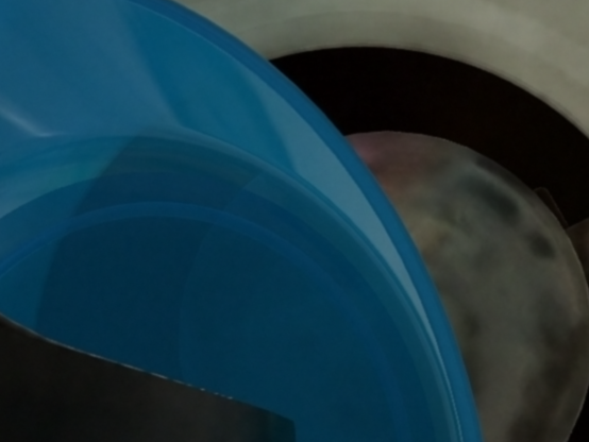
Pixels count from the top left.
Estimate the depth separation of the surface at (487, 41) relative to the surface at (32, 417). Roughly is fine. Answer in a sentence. That's about 6 inches.
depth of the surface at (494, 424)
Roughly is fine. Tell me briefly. 6 inches from the camera.
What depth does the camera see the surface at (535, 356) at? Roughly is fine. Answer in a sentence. It's roughly 6 inches from the lens.
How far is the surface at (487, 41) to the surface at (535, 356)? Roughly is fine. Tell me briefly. Roughly 2 inches.
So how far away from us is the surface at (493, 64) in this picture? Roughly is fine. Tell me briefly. 7 inches.
